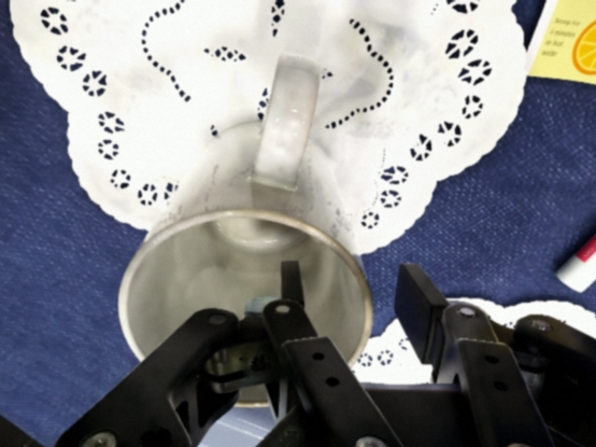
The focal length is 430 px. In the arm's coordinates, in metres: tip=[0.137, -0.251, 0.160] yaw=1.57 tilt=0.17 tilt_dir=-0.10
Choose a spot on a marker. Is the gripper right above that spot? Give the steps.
Marker: pixel (583, 266)
Spot straight below the gripper: (328, 196)
Gap right in the picture ≈ 0.160 m
Gap up in the picture ≈ -0.041 m
Picture right, in the arm's axes = (cos(yaw), sin(yaw)) = (cos(1.57), sin(1.57)) = (0.001, 1.000)
Picture up, in the arm's axes = (-sin(yaw), cos(yaw)) = (-1.000, 0.001)
Move = gap right * picture right + gap up * picture up = 0.160 * (0.001, 1.000) + (-0.041) * (-1.000, 0.001) = (0.041, 0.160) m
Target = tip + move = (0.137, -0.251) + (0.041, 0.160) = (0.178, -0.091) m
Distance to move = sqrt(0.041^2 + 0.160^2) = 0.165 m
Lined up (within 0.02 m)? 0.165 >= 0.02, so no
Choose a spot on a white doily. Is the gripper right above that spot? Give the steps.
White doily: pixel (399, 32)
Spot straight below the gripper: (328, 196)
Gap right in the picture ≈ 0.028 m
Gap up in the picture ≈ 0.083 m
Picture right, in the arm's axes = (cos(yaw), sin(yaw)) = (cos(1.57), sin(1.57)) = (0.001, 1.000)
Picture up, in the arm's axes = (-sin(yaw), cos(yaw)) = (-1.000, 0.001)
Move = gap right * picture right + gap up * picture up = 0.028 * (0.001, 1.000) + 0.083 * (-1.000, 0.001) = (-0.083, 0.028) m
Target = tip + move = (0.137, -0.251) + (-0.083, 0.028) = (0.054, -0.223) m
Distance to move = sqrt((-0.083)^2 + 0.028^2) = 0.088 m
Lined up (within 0.02 m)? 0.088 >= 0.02, so no
